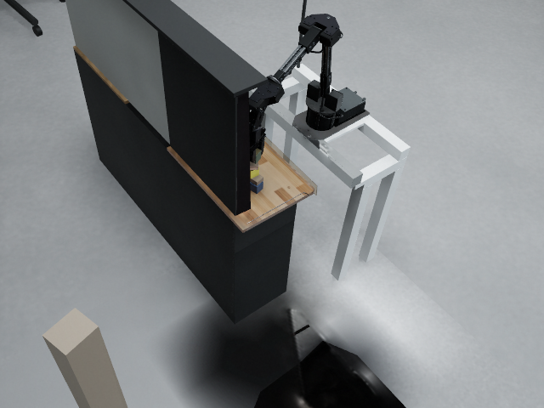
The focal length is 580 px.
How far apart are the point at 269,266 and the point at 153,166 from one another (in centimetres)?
50.4

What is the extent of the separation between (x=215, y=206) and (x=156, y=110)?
339 mm

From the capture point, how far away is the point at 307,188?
162.6 centimetres

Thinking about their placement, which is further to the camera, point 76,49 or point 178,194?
point 76,49

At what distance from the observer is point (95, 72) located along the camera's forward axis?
1.96 m

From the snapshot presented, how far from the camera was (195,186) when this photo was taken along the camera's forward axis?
5.477 ft

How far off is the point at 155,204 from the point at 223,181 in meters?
0.64

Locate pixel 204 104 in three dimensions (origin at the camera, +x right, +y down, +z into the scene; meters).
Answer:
(-0.164, -0.240, 1.398)

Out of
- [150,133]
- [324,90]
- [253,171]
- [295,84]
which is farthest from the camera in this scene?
[295,84]

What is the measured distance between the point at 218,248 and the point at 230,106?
585 millimetres

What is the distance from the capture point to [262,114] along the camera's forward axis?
1.42 meters

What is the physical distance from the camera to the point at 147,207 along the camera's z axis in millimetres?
2179

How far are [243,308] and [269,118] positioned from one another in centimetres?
65.3

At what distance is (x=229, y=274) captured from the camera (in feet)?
5.81

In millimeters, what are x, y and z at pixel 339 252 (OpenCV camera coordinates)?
(232, 168, 1977)

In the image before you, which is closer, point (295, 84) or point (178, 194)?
point (178, 194)

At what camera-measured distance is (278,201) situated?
5.203 feet

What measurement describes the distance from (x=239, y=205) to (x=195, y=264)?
1.832 feet

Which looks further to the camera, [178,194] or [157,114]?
[178,194]

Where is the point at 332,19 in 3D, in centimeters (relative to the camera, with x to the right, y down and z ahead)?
(15.5, -47.1, 146.9)

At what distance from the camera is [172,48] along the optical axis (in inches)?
55.30

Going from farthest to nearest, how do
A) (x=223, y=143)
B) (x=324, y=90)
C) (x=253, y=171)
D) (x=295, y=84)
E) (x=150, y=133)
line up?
1. (x=295, y=84)
2. (x=150, y=133)
3. (x=324, y=90)
4. (x=253, y=171)
5. (x=223, y=143)

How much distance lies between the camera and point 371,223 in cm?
199.6
